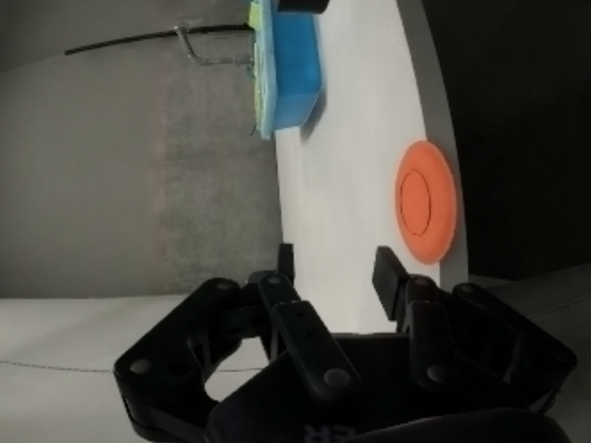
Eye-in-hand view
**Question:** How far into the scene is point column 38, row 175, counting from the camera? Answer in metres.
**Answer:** Approximately 1.308 meters

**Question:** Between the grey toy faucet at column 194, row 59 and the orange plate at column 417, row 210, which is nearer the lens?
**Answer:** The orange plate

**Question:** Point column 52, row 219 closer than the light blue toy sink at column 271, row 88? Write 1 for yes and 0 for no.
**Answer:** 0

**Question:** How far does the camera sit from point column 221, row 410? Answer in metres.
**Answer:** Approximately 0.067 meters

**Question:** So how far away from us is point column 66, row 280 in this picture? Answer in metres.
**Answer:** Approximately 1.314 meters

